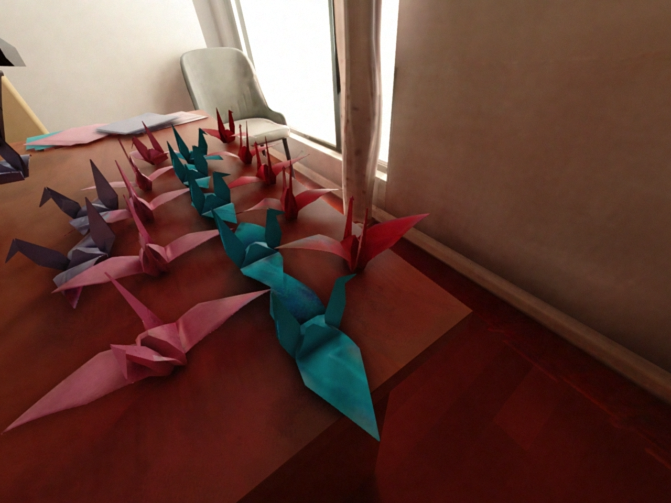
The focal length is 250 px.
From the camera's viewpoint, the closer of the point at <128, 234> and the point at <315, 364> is the point at <315, 364>.
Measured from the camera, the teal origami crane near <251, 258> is 200 mm away.
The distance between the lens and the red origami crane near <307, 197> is 263 mm.
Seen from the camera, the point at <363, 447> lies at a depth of 384 mm.
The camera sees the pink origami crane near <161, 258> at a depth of 207 mm.
